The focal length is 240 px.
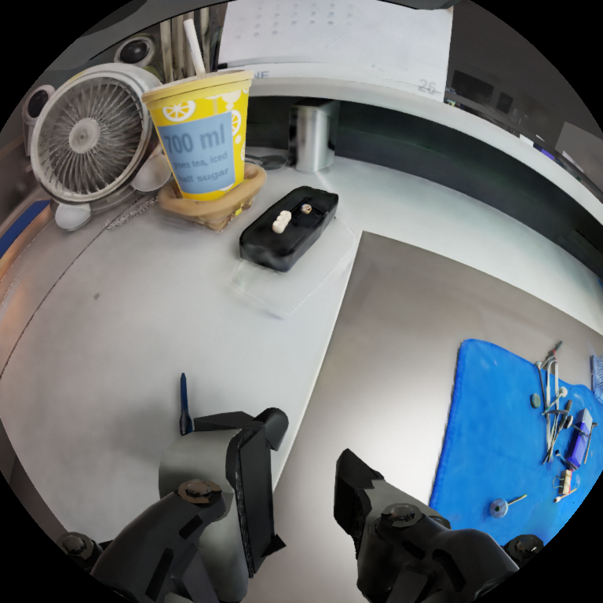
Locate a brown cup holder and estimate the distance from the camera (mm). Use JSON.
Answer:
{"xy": [226, 205], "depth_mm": 192}

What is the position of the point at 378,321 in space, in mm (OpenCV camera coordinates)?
(56, 15, 166)

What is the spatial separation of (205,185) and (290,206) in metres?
0.084

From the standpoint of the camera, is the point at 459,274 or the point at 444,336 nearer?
the point at 444,336

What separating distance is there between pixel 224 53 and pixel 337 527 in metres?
0.446

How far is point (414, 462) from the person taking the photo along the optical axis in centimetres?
10.8

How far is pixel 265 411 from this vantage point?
6.9 cm

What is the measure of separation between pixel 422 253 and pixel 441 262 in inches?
0.86

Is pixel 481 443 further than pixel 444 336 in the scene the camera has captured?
No

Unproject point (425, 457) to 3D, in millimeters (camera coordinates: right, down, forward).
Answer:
(76, 95, 109)

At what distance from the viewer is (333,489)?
0.102 metres

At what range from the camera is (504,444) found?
103 mm

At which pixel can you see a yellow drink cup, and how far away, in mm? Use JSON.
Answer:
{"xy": [204, 149], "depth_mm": 155}

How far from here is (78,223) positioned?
0.239 metres

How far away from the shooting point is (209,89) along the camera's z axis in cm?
11.2

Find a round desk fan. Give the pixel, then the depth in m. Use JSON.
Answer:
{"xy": [86, 139], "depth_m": 0.163}

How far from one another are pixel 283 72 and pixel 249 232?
0.683 feet

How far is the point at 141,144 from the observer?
21.6 cm

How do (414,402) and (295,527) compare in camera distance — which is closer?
(295,527)

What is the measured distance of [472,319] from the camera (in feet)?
0.552
